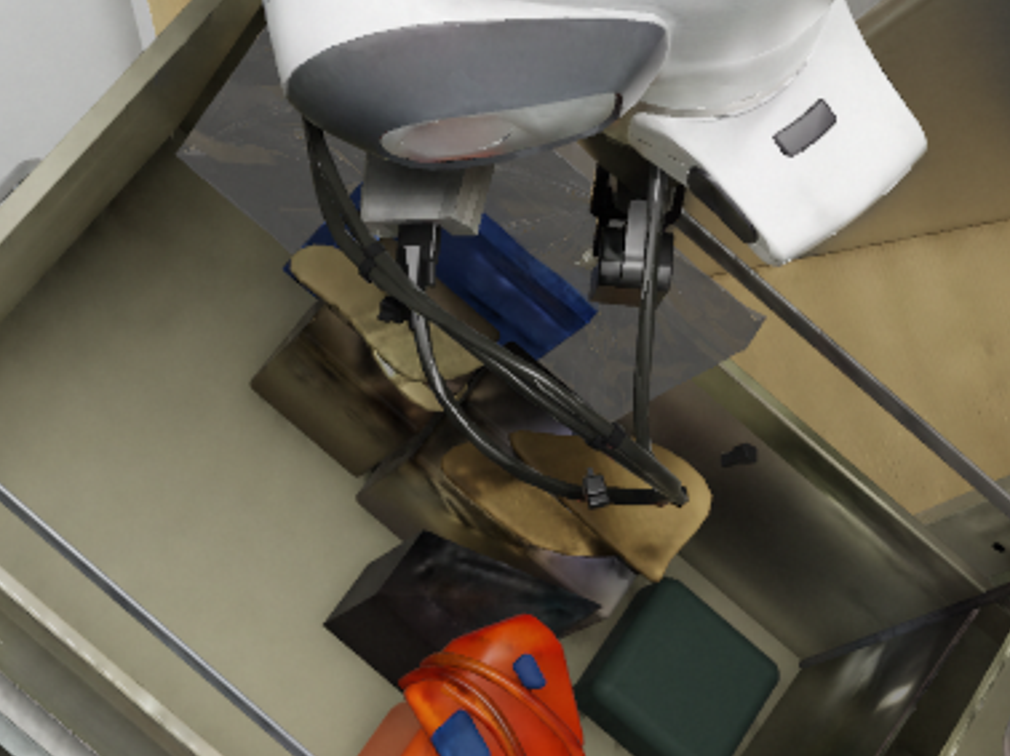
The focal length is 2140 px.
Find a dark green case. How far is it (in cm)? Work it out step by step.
Location: (677, 722)
Endpoints: (612, 630), (742, 741)
Span in pixels = √((742 - 612)² + (741 - 630)²) = 171 px
True span ≈ 8.9 cm
Depth = focal length × true span / span in pixels = 2140 × 8.9 / 171 = 111.4 cm
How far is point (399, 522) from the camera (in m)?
1.145
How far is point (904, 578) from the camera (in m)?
1.090
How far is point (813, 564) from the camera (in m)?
1.133
